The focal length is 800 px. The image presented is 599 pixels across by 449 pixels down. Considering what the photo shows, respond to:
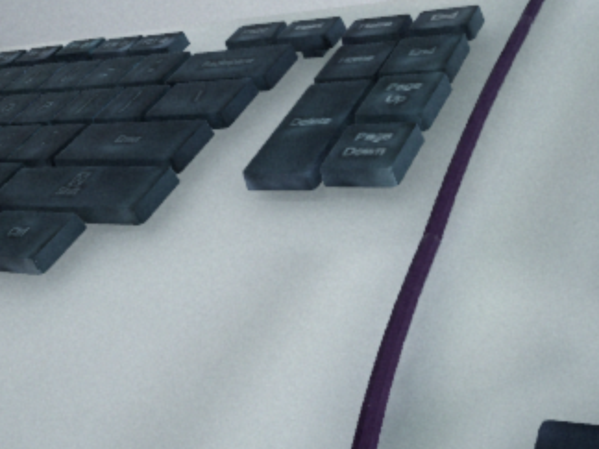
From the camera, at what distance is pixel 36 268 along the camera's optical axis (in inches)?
6.37

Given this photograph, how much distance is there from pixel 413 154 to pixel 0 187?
10.3cm

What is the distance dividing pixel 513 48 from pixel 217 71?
0.074 metres

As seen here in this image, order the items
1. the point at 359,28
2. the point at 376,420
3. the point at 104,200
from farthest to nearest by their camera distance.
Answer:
the point at 359,28 > the point at 104,200 > the point at 376,420

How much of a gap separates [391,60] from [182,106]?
52 millimetres

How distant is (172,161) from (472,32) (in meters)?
0.072

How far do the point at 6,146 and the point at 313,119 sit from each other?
90 mm

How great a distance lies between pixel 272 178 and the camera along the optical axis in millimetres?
156

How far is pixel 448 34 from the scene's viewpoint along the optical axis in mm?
175

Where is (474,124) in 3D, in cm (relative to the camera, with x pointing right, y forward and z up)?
(3.3, 15.1, 1.9)

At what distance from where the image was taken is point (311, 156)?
0.155m

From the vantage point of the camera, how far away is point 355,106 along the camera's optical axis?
16.6 centimetres

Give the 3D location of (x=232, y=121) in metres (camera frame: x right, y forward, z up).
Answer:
(-0.015, 0.186, 0.024)

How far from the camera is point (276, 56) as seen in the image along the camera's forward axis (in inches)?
7.80

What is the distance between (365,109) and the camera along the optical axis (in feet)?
0.531

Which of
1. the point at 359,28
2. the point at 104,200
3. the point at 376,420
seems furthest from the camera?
the point at 359,28

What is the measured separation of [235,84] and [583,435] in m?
0.129

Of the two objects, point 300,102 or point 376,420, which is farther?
point 300,102

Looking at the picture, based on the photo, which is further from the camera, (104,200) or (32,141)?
(32,141)

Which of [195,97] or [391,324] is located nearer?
[391,324]

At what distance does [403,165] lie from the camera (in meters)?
0.146

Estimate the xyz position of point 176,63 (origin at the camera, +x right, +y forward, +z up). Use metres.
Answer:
(-0.033, 0.217, 0.043)

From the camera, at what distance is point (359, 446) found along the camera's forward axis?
0.097 meters
